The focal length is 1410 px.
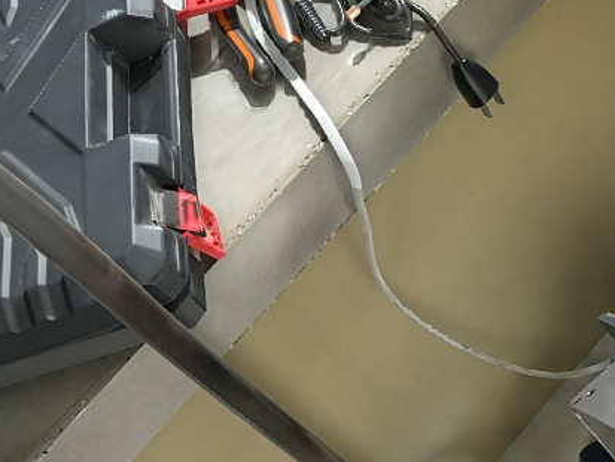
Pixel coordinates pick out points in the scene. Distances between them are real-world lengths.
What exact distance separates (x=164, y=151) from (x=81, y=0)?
0.472 ft

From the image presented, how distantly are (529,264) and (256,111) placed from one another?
0.353 metres

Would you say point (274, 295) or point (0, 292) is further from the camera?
point (274, 295)

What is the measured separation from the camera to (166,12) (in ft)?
3.098

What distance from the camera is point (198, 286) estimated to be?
861 mm

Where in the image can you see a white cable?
[355, 185]

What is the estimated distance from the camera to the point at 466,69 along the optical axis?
91.5 centimetres

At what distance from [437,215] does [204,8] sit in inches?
9.59

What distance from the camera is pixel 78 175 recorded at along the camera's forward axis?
2.869 ft

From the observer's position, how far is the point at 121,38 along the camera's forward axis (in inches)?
36.87

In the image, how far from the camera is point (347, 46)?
93.4cm

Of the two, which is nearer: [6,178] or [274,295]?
[6,178]

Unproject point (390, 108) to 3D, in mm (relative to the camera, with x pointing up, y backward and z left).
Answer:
(80, -924, -54)

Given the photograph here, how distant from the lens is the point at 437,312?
113.7 cm

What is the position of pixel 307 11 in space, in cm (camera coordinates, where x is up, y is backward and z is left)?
(14.6, -94.8, 0.0)

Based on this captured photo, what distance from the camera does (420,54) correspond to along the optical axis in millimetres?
916

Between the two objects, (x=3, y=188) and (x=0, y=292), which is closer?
(x=3, y=188)

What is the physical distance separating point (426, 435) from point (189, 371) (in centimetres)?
45.5
